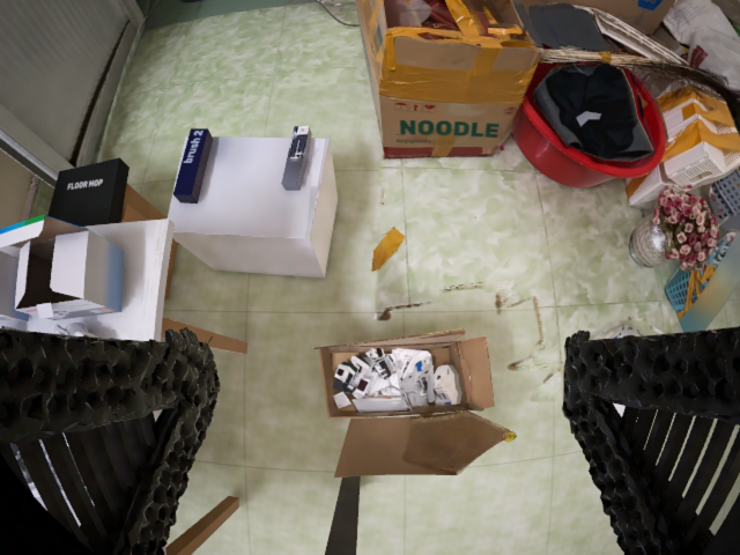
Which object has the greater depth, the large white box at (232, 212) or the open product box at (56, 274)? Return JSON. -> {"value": "large white box"}
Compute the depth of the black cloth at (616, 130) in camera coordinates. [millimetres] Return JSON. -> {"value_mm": 778}
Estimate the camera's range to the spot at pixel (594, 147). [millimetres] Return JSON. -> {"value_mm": 802}
